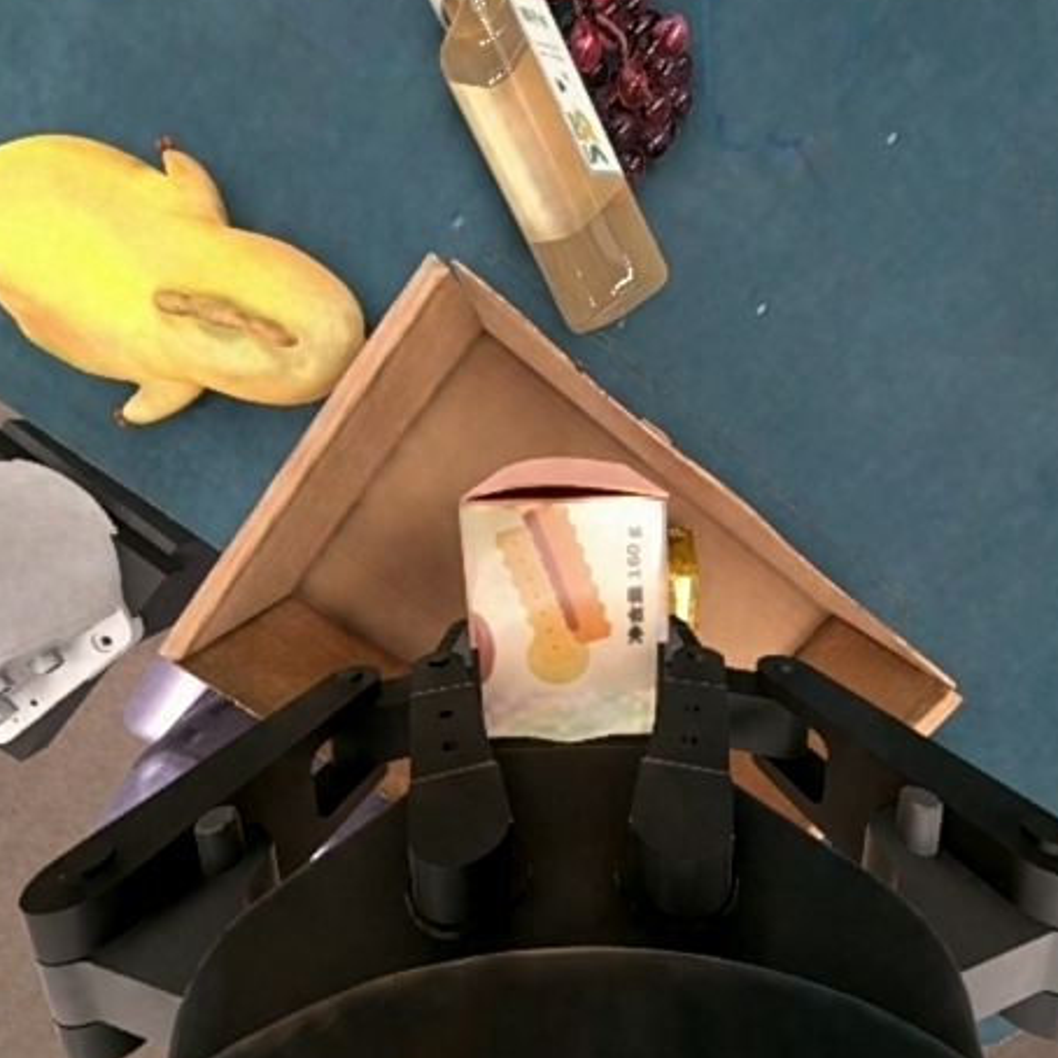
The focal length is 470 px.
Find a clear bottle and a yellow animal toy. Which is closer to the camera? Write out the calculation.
Clear bottle: pixel (611, 273), depth: about 25.9 cm
Yellow animal toy: pixel (252, 318), depth: about 23.1 cm
Depths: 23.1 < 25.9
Answer: yellow animal toy
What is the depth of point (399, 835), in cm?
6.4
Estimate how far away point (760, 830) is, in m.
0.064
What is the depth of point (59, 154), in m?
0.226
